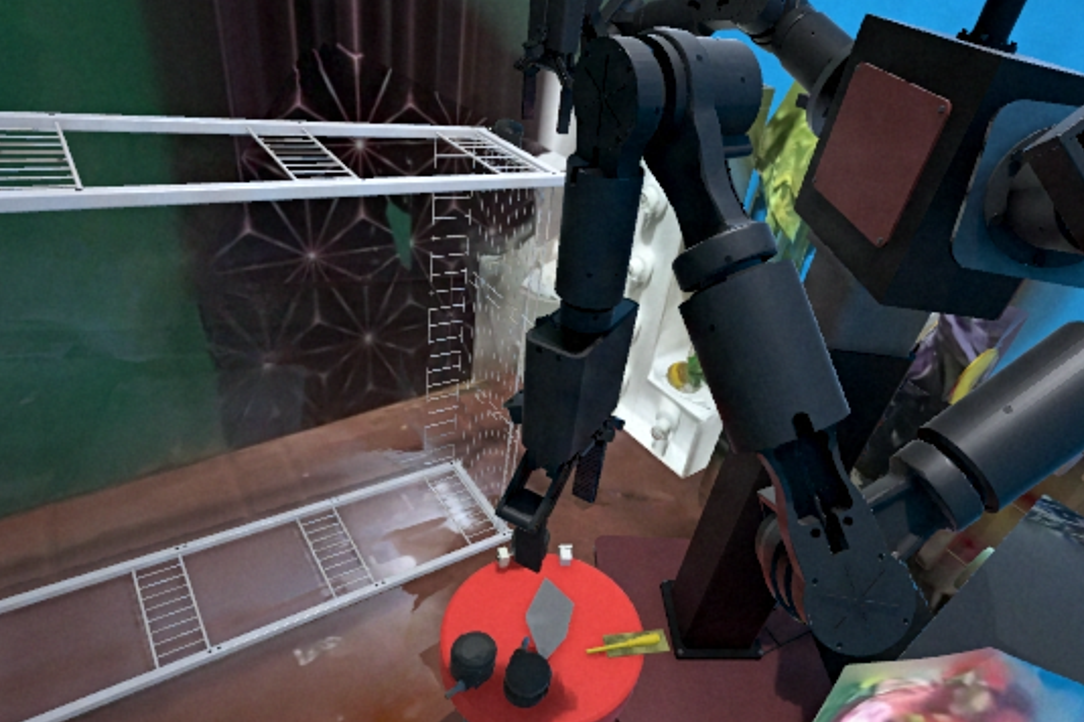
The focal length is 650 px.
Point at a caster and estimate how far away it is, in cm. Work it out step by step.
Pixel: (480, 662)
Opposite edges: (469, 689), (476, 630)
Span in the image = √((476 − 469)² + (689 − 630)²) = 59 px
Actual span ≈ 6.3 cm
Distance from the camera = focal length × actual span / span in the image = 650 × 6.3 / 59 = 69.4 cm
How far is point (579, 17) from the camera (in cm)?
103.3
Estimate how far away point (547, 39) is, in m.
1.051
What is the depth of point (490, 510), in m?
1.545
